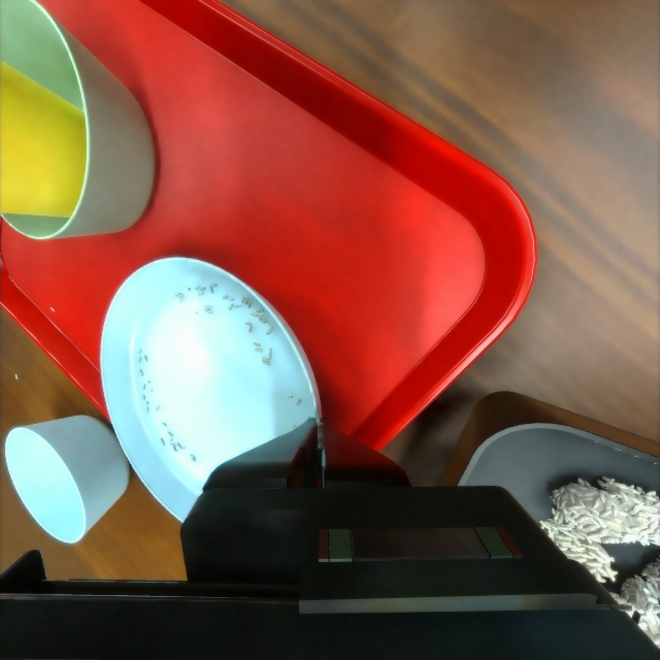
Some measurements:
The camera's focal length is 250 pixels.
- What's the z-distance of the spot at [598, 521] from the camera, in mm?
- It's roughly 112 mm from the lens.
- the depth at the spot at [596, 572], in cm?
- Estimated at 12.3 cm.
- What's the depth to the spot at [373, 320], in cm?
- Maybe 14.4 cm.
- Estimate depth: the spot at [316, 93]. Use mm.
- Approximately 123 mm.
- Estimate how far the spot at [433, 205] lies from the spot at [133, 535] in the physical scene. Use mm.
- roughly 443 mm
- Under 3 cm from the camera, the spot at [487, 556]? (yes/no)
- No
